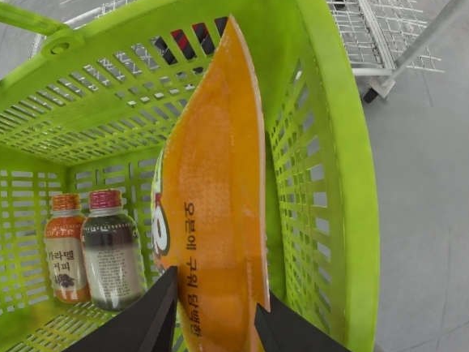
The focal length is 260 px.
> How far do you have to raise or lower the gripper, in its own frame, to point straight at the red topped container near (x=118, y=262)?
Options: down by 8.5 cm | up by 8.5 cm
down by 8.5 cm
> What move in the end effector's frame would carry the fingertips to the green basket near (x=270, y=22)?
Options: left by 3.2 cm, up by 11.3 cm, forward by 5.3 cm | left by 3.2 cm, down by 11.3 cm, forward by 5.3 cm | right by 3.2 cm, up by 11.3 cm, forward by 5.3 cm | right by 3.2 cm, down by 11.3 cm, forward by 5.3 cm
right by 3.2 cm, up by 11.3 cm, forward by 5.3 cm
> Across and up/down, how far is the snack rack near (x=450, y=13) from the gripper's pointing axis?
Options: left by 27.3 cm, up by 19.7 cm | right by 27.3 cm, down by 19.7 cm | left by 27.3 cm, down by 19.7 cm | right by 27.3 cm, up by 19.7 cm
right by 27.3 cm, up by 19.7 cm
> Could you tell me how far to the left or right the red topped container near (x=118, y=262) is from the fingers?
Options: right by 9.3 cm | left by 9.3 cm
left by 9.3 cm
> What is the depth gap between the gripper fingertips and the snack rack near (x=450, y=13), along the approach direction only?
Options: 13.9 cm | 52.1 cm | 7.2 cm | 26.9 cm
13.9 cm
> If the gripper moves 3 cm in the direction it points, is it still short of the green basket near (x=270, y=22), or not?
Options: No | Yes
Yes
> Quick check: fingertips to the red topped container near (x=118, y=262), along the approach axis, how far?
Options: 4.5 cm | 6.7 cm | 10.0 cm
10.0 cm
